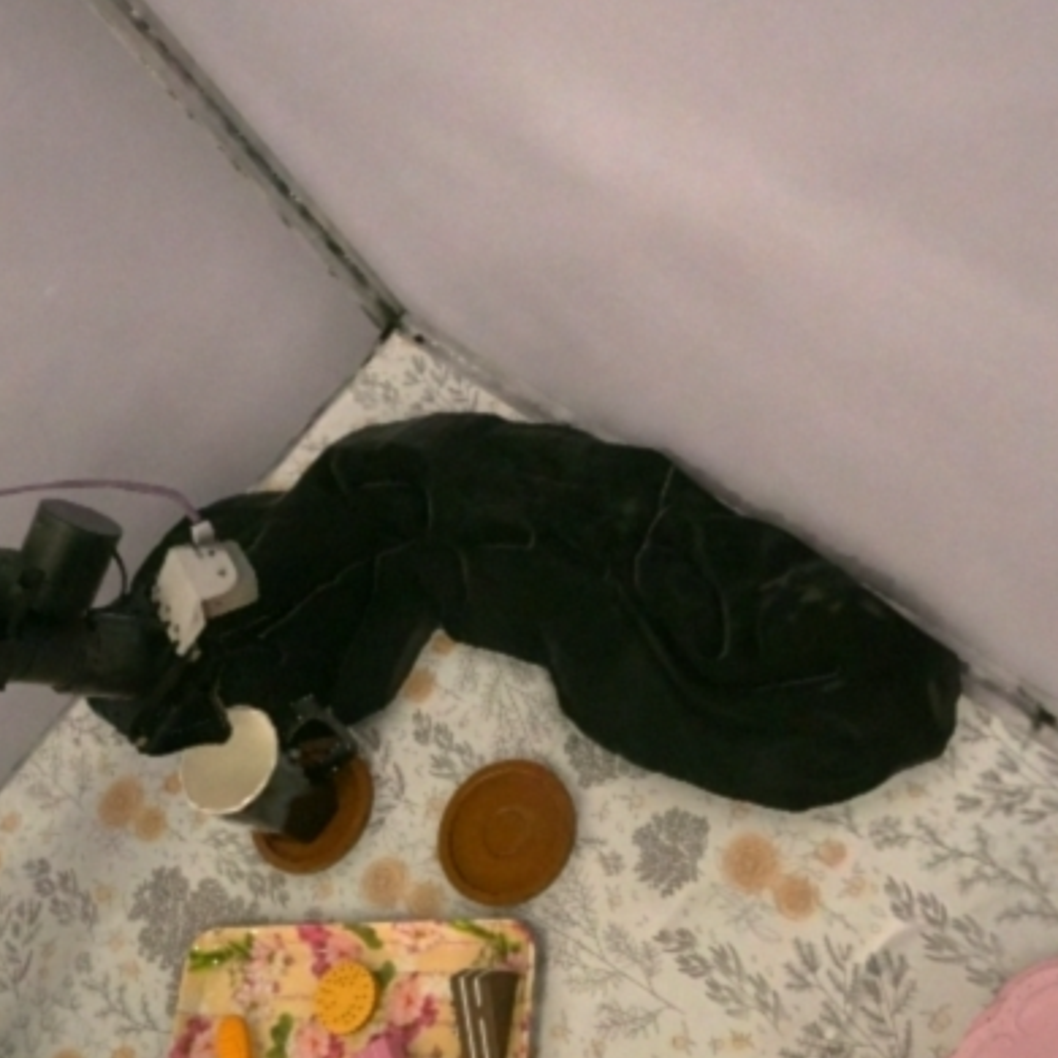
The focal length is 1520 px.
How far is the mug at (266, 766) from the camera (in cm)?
111.4
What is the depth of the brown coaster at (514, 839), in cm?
111.3
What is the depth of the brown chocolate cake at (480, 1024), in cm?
105.6
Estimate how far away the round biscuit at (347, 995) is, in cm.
107.7
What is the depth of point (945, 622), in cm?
106.8
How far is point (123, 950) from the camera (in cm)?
123.1
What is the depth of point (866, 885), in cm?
101.1
